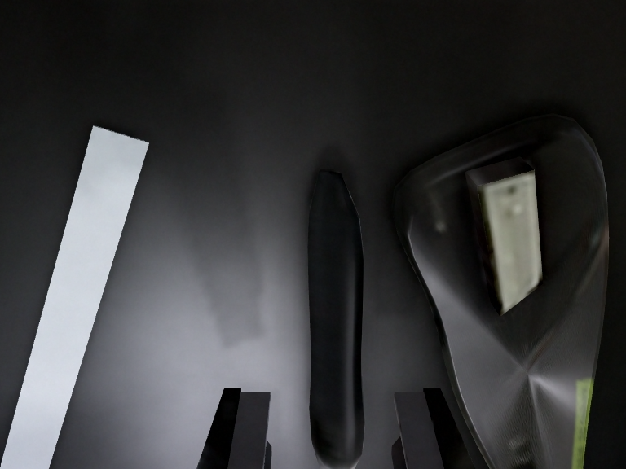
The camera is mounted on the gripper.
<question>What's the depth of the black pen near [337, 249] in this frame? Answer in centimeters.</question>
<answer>17.9 cm</answer>
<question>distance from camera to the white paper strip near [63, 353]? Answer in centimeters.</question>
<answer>19.3 cm</answer>
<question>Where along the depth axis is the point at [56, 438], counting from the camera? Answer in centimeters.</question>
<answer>20.5 cm</answer>
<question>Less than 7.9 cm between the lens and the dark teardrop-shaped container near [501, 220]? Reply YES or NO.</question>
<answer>NO</answer>
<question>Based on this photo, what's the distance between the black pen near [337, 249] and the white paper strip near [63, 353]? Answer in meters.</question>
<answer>0.080 m</answer>
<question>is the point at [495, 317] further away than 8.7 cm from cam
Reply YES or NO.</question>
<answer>YES</answer>
